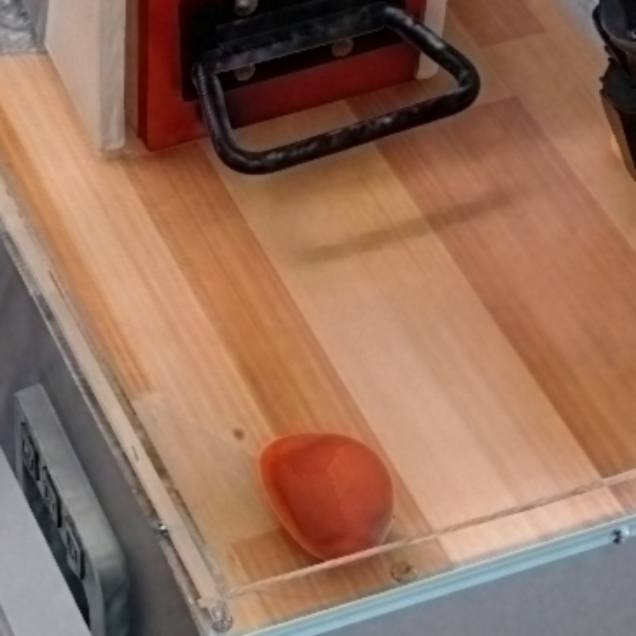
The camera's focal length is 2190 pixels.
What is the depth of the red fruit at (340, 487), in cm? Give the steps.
Physical span ≈ 3.8 cm
Edges: (274, 508), (389, 473)
Apparent span = √((389 − 274)² + (508 − 473)²) = 120 px
Distance = focal length × physical span / apparent span = 2190 × 3.8 / 120 = 69.3 cm
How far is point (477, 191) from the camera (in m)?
0.802
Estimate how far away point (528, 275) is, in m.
0.773
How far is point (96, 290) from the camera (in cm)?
77.2
